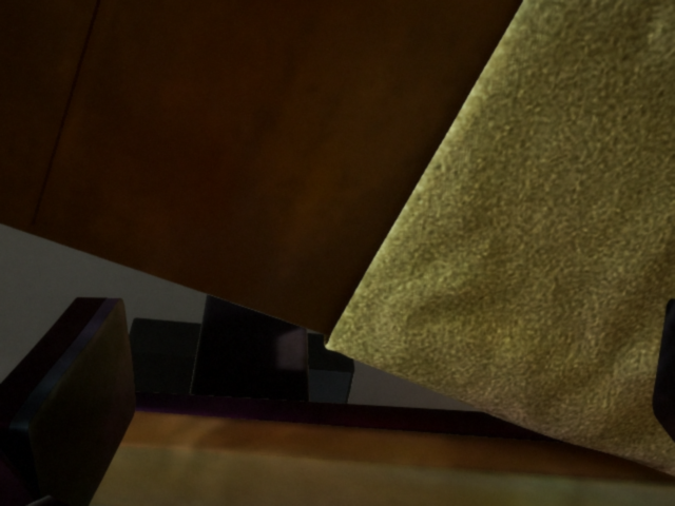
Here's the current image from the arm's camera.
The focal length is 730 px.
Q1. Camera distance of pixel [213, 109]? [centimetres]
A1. 33.0 cm

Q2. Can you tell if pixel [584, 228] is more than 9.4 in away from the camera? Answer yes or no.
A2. yes

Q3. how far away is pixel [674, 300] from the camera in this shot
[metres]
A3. 0.113 m

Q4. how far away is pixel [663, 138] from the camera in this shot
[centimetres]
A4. 34.2 cm

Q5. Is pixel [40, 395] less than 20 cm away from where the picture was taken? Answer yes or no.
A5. yes

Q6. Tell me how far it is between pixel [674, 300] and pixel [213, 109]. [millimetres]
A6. 253 mm

